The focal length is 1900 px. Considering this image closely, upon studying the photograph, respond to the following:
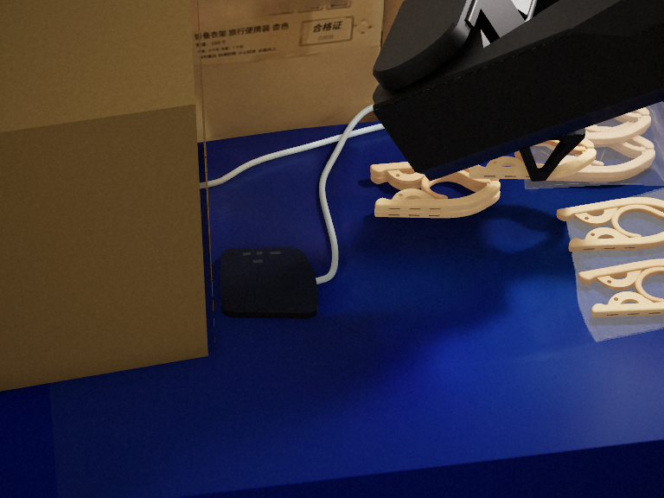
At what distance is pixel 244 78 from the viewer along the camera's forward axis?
1.940m

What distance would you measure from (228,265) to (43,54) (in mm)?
330

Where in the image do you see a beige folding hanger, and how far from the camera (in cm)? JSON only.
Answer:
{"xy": [654, 205], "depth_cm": 190.4}

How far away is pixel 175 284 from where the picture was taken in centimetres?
169.0

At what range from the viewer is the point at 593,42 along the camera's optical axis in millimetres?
1336

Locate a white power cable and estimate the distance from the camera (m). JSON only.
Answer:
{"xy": [317, 143], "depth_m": 1.976}

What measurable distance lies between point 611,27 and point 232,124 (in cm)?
71.7

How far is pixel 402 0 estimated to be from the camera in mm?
1948

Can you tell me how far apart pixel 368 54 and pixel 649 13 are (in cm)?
67.2

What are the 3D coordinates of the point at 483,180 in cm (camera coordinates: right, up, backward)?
(15.3, 6.9, -192.0)

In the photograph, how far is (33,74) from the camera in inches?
62.27

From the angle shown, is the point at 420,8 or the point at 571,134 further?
the point at 571,134

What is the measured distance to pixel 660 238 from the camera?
186.8 centimetres

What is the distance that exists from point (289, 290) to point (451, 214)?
0.196 m

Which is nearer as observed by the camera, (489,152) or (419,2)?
(489,152)

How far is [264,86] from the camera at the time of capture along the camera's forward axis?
1954 millimetres

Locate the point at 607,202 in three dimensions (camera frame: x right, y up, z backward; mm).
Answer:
(276, 46, -1905)

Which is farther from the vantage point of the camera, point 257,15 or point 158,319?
point 257,15

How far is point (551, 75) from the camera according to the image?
53.97 inches
